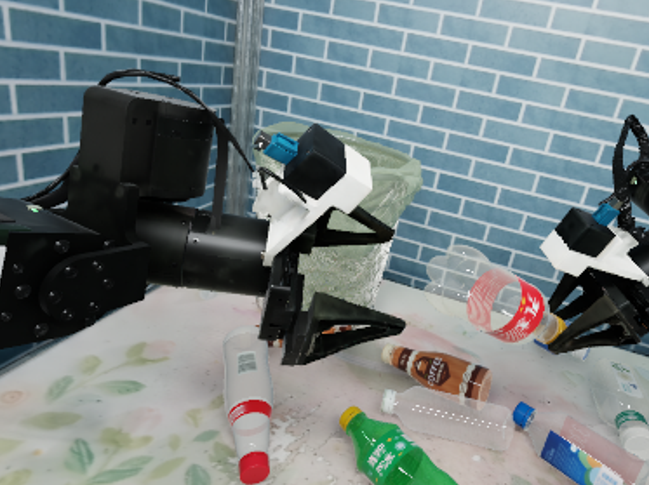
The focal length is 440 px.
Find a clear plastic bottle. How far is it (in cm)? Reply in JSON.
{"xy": [498, 310], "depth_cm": 35.8}
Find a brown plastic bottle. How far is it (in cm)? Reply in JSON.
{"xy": [413, 364], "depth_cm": 63.9}
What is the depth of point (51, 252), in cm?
21.2
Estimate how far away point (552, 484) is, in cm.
52.9
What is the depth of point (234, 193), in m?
0.994
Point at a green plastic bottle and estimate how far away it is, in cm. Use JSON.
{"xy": [395, 454], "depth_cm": 45.2}
